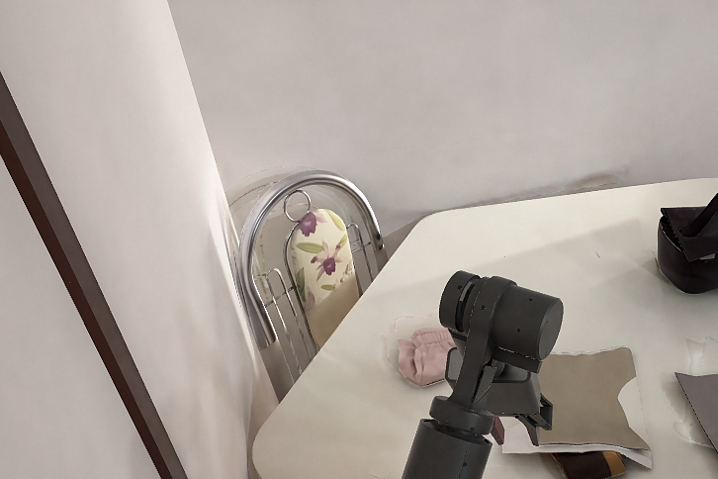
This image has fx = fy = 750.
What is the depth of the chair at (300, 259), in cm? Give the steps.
True span: about 35.8 cm
Edge pixels: (250, 326), (356, 187)
Apparent span = sqrt((356 - 250)^2 + (326 - 187)^2) = 175 px
Depth = focal length * true span / apparent span = 750 * 35.8 / 175 = 153.4 cm
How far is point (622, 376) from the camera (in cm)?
124.1
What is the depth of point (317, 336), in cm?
158.2
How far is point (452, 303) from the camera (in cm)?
69.8
